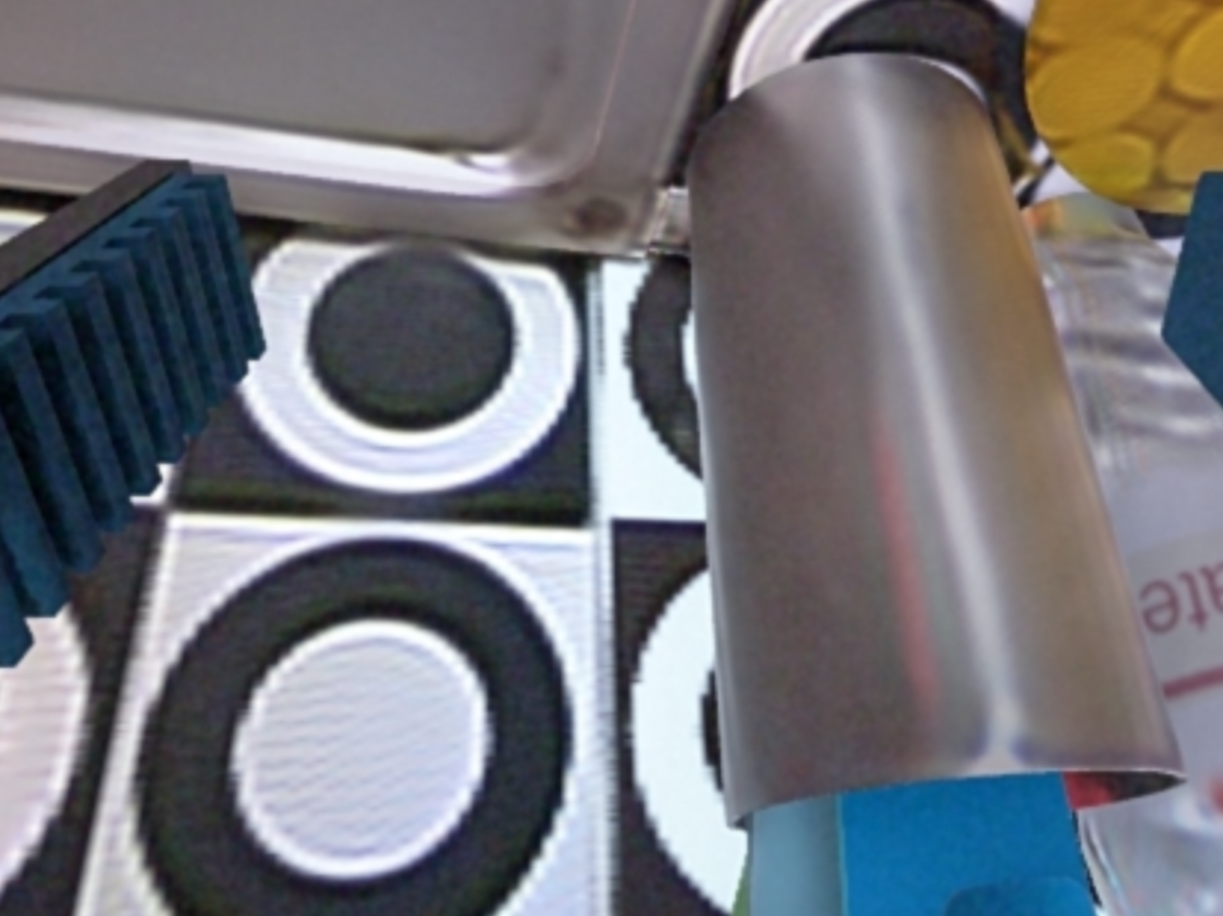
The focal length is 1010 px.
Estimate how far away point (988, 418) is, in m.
0.19
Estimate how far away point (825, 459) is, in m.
0.19
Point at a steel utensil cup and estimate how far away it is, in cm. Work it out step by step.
Location: (861, 308)
Edges: (700, 449), (1084, 423)
Span in pixels = sqrt((1084 - 700)^2 + (449 - 423)^2) = 385 px
Real span ≈ 7.9 cm
Depth = focal length * real span / span in pixels = 1010 * 7.9 / 385 = 20.7 cm
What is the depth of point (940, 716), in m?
0.16
